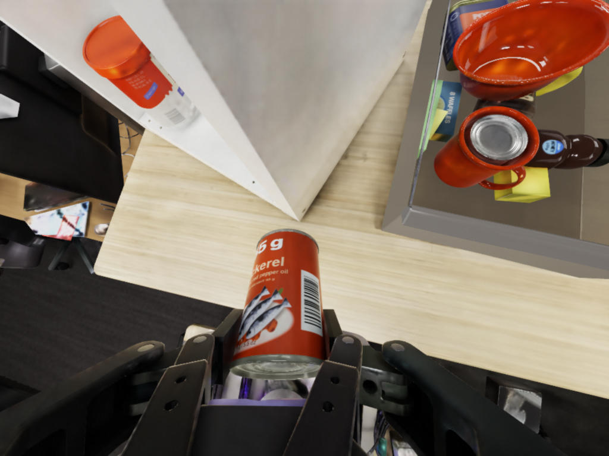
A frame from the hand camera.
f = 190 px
Q1. Distance from the end of the fingers to the red mug at (454, 170), please. Report lengths in cm.
A1. It measures 31.8 centimetres.

